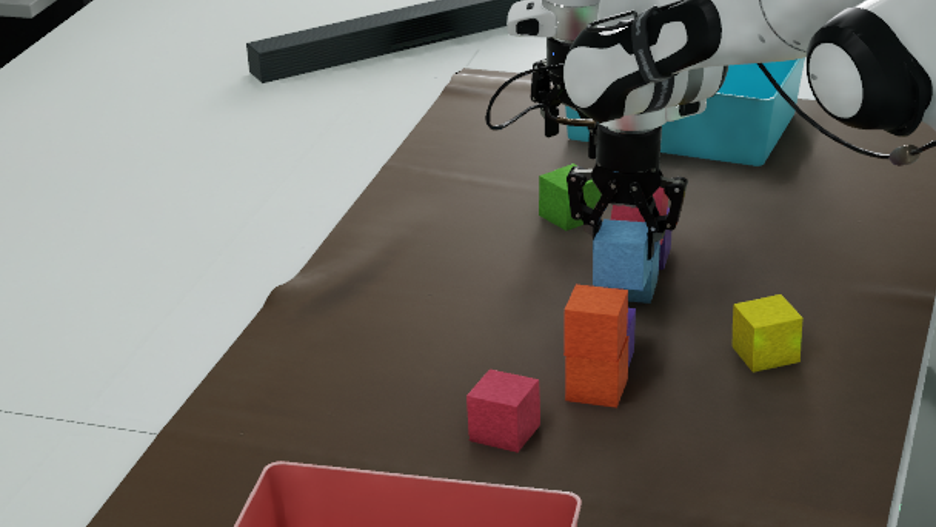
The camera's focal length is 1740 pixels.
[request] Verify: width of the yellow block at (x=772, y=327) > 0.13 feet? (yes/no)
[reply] Yes.
